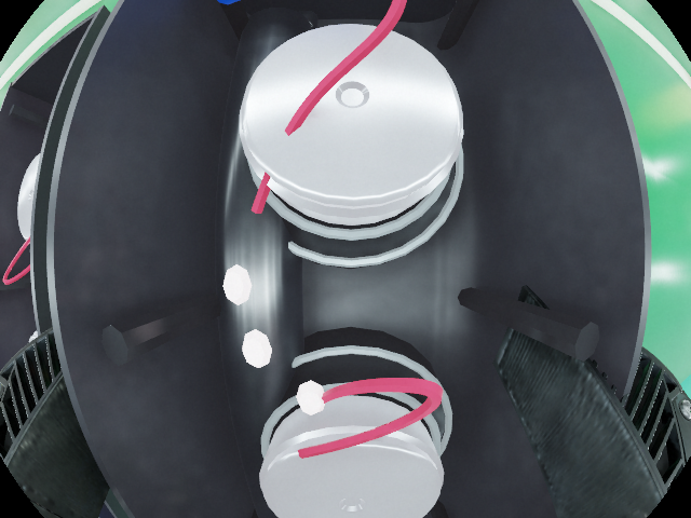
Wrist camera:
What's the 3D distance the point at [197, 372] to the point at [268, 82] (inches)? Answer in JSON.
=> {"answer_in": 2.7}
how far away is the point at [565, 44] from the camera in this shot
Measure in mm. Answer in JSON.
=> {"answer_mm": 30}
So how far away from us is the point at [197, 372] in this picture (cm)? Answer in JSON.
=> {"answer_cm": 6.1}
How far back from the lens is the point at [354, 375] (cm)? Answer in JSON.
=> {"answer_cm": 6.4}
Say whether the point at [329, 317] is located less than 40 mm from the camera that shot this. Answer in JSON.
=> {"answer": false}
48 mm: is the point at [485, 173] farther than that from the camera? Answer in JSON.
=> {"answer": true}
